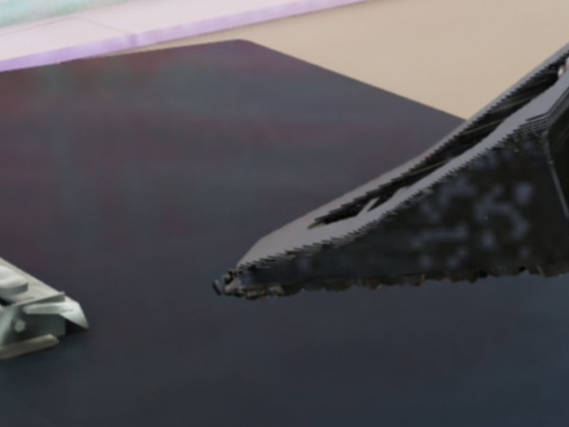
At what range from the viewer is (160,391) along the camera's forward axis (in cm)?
49.3

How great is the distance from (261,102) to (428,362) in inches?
8.40

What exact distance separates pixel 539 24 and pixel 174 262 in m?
0.28

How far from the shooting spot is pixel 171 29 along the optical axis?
0.79 m

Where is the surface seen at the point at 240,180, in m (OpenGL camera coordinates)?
(-0.013, 0.009, -0.632)

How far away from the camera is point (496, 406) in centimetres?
49.1

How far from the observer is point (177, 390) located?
1.619 ft

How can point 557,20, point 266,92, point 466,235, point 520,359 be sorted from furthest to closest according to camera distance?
point 557,20 > point 266,92 > point 520,359 > point 466,235

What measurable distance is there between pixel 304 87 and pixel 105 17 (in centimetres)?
10.6

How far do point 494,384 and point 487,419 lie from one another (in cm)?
1.9

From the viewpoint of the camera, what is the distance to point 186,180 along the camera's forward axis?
0.63m

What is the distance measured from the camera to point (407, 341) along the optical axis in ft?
1.72

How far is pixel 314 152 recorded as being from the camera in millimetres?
660

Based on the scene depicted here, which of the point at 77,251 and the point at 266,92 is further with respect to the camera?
the point at 266,92

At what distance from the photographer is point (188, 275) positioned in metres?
0.56

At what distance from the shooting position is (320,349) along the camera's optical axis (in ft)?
1.70

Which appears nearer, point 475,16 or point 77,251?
point 77,251

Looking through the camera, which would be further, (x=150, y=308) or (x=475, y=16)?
(x=475, y=16)

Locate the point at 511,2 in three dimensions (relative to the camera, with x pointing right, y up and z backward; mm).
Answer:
(85, 79, -839)

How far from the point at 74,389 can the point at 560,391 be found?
10.9 centimetres

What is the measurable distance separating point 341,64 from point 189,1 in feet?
0.27

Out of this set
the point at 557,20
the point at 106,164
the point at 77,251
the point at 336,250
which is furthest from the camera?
the point at 557,20

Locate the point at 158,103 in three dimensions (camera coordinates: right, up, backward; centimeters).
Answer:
(-4.0, 3.5, -70.3)
